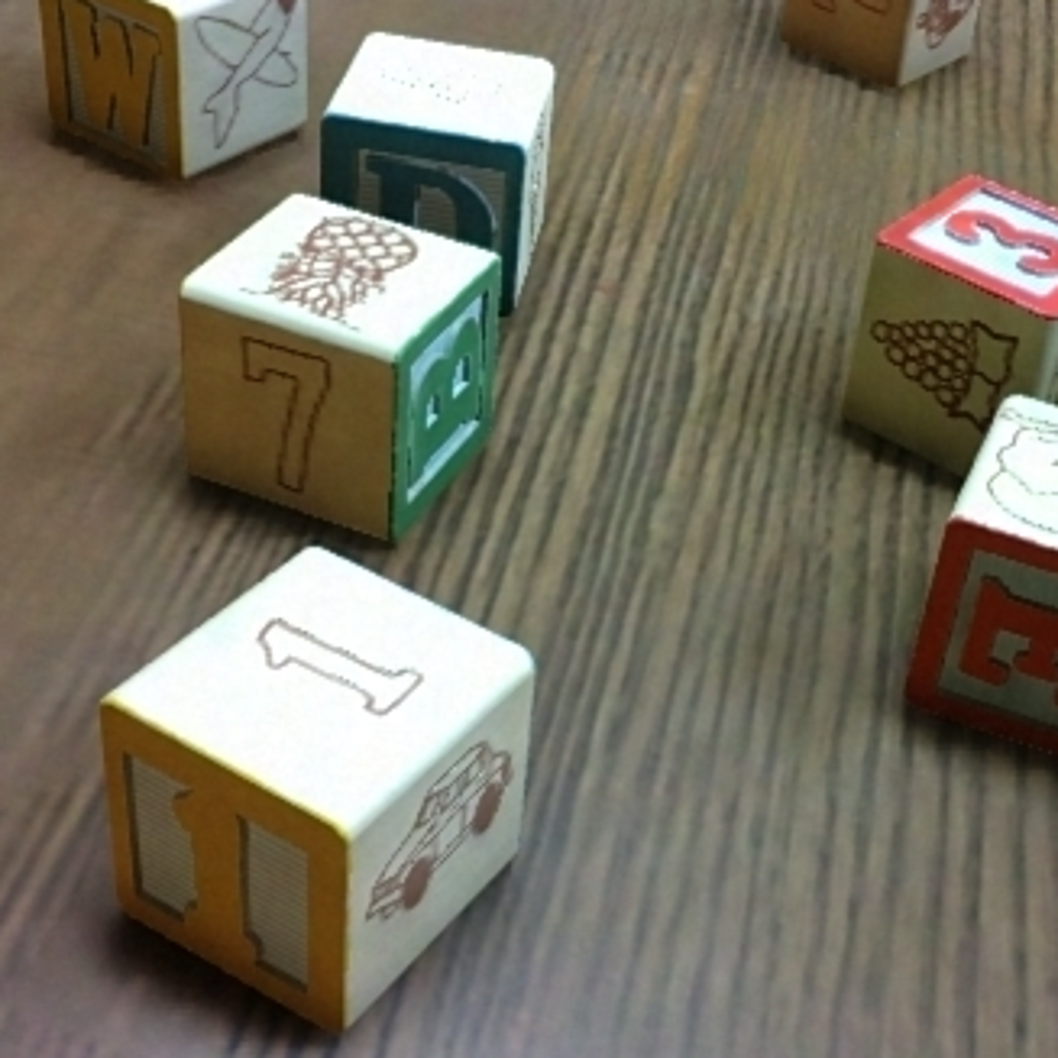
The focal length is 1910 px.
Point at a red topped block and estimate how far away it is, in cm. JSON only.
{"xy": [981, 253], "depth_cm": 27.1}
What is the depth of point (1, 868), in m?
0.199
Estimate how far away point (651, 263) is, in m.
0.316
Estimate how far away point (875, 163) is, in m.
0.357
